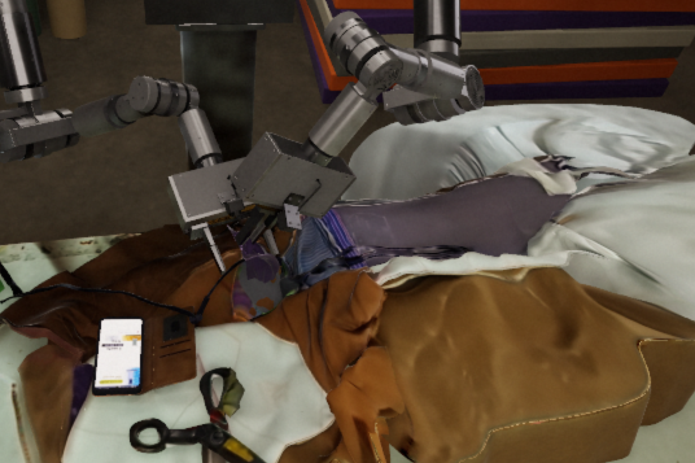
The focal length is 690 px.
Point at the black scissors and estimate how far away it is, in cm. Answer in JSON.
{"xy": [214, 431], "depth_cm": 105.1}
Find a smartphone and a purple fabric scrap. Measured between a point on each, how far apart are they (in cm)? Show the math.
Smartphone: pixel (136, 356), depth ≈ 118.2 cm
Purple fabric scrap: pixel (254, 260), depth ≈ 105.0 cm
Gap across the image ≈ 27.9 cm
Depth gap = 118.2 − 105.0 = 13.2 cm
Distance = √(gap across the image² + depth gap²) = √(27.9² + 13.2²) = 30.9 cm
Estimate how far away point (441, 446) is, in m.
1.034
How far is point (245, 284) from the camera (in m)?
1.293
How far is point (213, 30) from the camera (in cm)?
129.0
